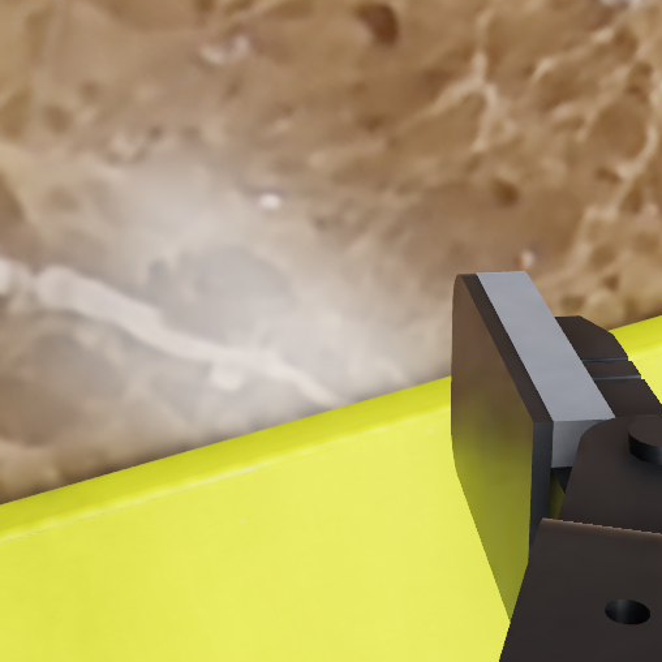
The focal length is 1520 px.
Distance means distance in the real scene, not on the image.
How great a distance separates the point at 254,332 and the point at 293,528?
2.7 centimetres

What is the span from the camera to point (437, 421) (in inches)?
8.05

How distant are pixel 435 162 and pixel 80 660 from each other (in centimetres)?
8.5

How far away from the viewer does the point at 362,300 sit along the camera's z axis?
0.207 meters

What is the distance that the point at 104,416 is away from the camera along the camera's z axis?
211mm

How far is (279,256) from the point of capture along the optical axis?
0.204m

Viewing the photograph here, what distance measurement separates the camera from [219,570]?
210 mm

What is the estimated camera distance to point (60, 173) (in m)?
0.197

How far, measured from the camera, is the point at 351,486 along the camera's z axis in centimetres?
20.7

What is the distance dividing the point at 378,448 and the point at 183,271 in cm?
3.5

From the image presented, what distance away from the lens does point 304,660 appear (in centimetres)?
21.7

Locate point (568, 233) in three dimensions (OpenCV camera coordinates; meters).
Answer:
(0.032, -0.013, 0.206)

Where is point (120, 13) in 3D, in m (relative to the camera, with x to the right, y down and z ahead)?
(-0.027, -0.040, 0.190)

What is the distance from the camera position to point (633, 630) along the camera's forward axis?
83mm

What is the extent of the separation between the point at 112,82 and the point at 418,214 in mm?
44

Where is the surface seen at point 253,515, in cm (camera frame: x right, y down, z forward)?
(-1.1, 2.5, 20.8)

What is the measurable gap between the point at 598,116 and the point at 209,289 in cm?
5.7

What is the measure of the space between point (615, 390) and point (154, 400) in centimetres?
9.1
